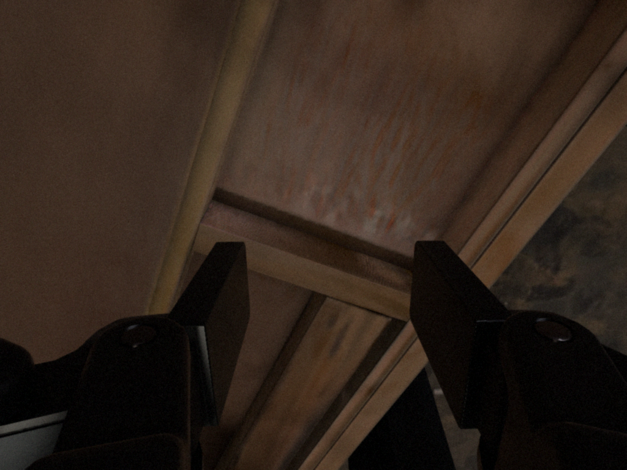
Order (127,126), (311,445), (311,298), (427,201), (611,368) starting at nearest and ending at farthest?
(611,368) < (127,126) < (427,201) < (311,298) < (311,445)

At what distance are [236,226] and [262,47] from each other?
0.363ft

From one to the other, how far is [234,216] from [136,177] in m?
0.07

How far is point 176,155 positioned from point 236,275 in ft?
0.52

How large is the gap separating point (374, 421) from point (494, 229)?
200mm

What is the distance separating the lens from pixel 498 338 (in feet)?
0.20

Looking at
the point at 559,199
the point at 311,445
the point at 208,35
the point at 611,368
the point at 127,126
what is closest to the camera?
the point at 611,368

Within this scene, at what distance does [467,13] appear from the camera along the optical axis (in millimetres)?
224

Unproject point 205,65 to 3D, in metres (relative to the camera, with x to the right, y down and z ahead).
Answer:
(-0.054, -0.086, 0.200)

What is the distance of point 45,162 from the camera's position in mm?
227

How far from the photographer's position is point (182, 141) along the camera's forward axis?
220 millimetres

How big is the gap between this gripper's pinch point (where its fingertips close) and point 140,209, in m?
0.18

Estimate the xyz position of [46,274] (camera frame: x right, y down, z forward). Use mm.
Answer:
(-179, 26, 266)

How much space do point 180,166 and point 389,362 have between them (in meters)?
0.21

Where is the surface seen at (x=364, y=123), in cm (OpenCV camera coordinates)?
(3.2, -7.1, 25.6)

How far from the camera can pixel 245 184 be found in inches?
10.91

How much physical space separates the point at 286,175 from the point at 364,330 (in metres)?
0.13

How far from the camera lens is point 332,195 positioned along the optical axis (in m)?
0.28

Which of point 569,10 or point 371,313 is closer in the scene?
point 569,10

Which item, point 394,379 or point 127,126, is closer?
point 127,126

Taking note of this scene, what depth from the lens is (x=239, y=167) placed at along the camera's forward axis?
0.27 meters

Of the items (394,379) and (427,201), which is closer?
(427,201)

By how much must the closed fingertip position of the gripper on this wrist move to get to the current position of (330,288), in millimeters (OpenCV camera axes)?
(8, 27, 176)

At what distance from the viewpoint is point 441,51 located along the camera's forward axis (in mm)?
234

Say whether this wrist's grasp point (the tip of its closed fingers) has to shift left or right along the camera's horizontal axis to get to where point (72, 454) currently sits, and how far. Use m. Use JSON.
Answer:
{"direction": "left", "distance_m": 0.023}

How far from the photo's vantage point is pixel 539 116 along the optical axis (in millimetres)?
233

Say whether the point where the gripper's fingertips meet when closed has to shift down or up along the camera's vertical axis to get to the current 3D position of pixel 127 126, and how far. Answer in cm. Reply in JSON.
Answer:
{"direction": "up", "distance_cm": 6.9}
